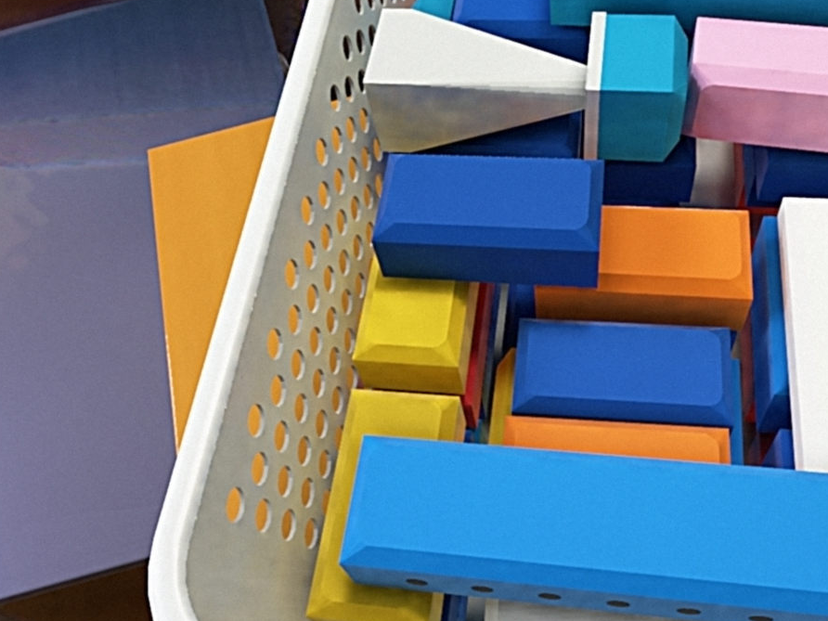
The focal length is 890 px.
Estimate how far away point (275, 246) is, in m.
0.239
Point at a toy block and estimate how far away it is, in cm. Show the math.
Pixel: (443, 72)
Edges: (363, 78), (686, 88)
Size in pixels = sqrt((686 - 363)**2 + (88 - 78)**2) = 323 px
Real size ~ 9.7 cm
Depth = focal length * real size / size in pixels = 890 * 9.7 / 323 = 26.7 cm
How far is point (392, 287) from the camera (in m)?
0.271
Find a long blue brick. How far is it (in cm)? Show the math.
Pixel: (743, 573)
Edges: (632, 613), (648, 458)
Size in pixels = sqrt((648 - 632)**2 + (613 - 458)**2) = 156 px
Real size ~ 3.7 cm
Depth = focal length * real size / size in pixels = 890 * 3.7 / 156 = 21.1 cm
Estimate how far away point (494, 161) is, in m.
0.261
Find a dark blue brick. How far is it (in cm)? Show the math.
Pixel: (543, 201)
Edges: (377, 212), (601, 224)
Size in pixels = sqrt((601 - 377)**2 + (224 - 212)**2) = 224 px
Real size ~ 6.4 cm
Depth = focal length * real size / size in pixels = 890 * 6.4 / 224 = 25.4 cm
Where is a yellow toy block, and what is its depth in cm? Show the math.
Pixel: (401, 319)
Edges: (361, 318), (472, 333)
Size in pixels = sqrt((472 - 361)**2 + (333 - 318)**2) = 112 px
Real size ~ 3.6 cm
Depth = focal length * real size / size in pixels = 890 * 3.6 / 112 = 28.6 cm
